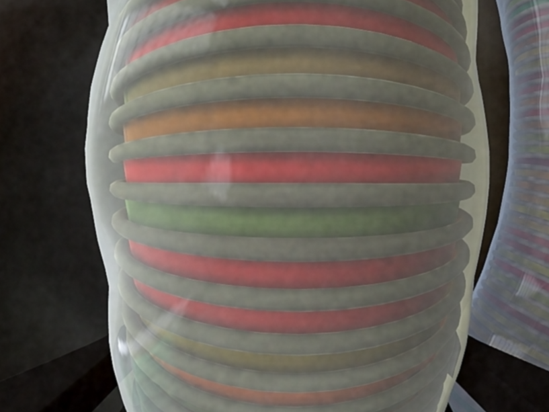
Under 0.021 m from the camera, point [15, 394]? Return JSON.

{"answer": false}

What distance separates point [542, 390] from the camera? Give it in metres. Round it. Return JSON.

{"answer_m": 0.04}

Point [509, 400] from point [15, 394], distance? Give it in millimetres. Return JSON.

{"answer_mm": 95}

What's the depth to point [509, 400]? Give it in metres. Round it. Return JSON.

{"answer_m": 0.05}

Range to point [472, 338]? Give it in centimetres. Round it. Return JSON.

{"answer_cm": 7}

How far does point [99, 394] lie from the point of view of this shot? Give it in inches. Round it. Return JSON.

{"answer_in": 2}

